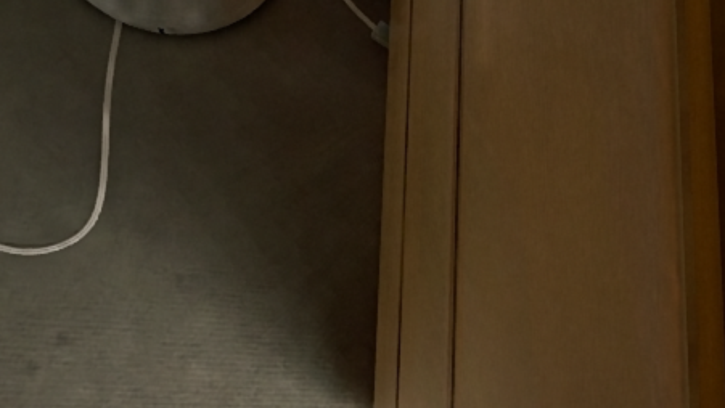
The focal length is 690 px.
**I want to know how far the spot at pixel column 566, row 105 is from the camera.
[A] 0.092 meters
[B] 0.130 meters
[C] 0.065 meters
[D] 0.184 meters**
D

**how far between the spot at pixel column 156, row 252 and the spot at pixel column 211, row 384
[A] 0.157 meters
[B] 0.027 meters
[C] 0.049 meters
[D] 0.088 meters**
A

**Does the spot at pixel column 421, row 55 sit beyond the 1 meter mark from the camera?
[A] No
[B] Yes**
A

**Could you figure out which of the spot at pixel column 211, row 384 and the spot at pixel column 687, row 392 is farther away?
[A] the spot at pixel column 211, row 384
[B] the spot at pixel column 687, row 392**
A

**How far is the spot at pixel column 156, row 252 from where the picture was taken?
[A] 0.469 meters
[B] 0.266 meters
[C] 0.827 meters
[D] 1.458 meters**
C

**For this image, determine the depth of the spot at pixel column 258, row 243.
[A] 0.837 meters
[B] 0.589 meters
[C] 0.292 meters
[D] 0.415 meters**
A

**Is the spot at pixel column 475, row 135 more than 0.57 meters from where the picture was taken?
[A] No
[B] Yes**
A

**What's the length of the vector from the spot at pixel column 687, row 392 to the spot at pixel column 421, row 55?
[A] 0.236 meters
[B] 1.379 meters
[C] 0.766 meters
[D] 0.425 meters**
D

